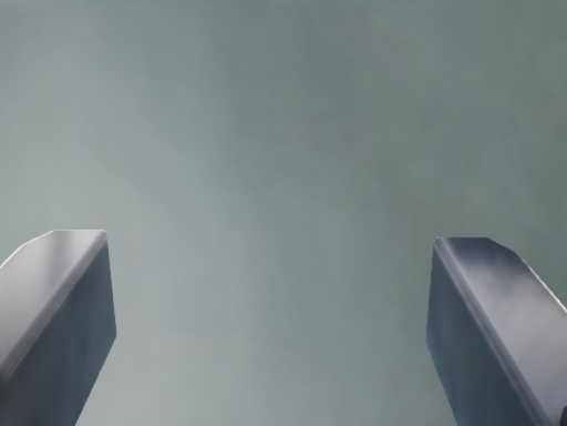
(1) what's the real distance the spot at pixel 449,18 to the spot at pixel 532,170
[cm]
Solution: 4.9 cm
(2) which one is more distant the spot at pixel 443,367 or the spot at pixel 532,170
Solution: the spot at pixel 532,170
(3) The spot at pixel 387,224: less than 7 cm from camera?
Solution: nope
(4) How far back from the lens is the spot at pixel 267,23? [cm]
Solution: 17.1 cm
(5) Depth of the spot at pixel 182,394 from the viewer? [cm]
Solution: 16.6 cm
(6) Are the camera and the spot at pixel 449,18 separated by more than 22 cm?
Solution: nope
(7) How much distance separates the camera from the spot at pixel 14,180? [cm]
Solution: 17.1 cm
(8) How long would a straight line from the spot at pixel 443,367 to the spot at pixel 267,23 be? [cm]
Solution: 12.5 cm
